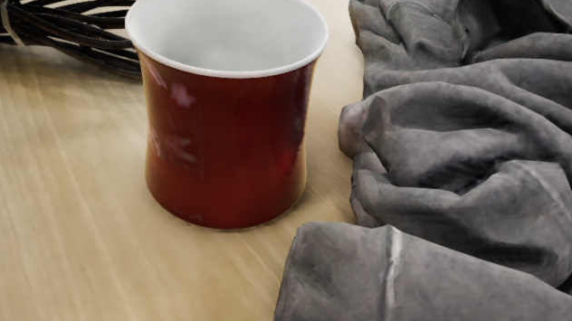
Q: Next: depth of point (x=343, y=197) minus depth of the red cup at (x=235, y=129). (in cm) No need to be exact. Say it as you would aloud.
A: six centimetres
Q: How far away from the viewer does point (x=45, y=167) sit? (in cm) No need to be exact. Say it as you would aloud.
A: twenty-seven centimetres
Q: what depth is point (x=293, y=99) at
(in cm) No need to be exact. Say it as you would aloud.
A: twenty-two centimetres
